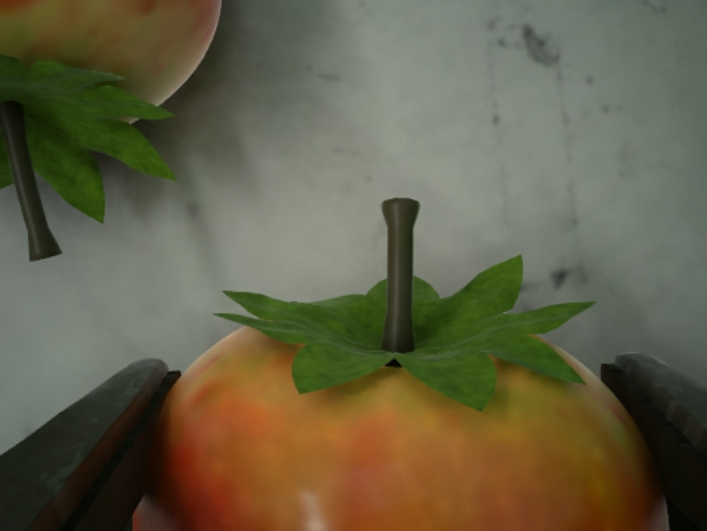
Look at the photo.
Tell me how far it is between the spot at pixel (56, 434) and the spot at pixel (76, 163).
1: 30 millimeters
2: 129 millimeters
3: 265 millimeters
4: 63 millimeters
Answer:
4
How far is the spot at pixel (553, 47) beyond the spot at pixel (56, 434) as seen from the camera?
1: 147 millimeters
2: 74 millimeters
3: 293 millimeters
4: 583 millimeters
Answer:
2
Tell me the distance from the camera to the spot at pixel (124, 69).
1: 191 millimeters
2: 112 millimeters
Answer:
2
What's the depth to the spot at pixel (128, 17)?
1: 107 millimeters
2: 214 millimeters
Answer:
1
